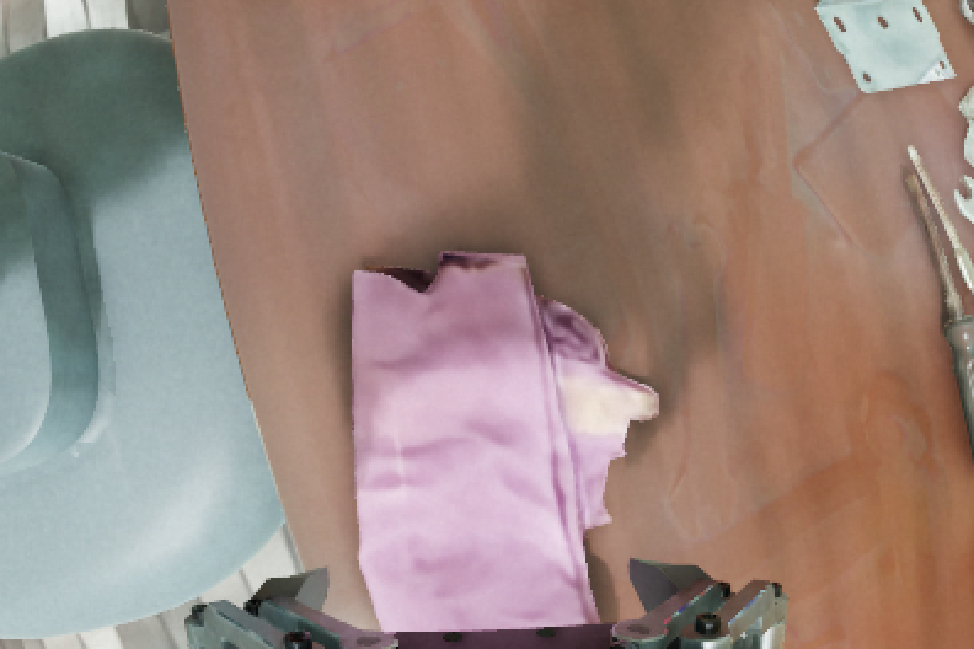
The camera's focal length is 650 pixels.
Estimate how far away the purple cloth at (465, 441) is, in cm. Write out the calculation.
Actual size ~ 10.7 cm
Opposite edges: (354, 441), (624, 441)
Size in the image = 624 - 354 = 270 px
Distance = focal length * actual size / size in the image = 650 * 10.7 / 270 = 25.8 cm
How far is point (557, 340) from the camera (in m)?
0.252
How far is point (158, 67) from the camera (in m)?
0.440
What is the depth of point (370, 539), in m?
0.246
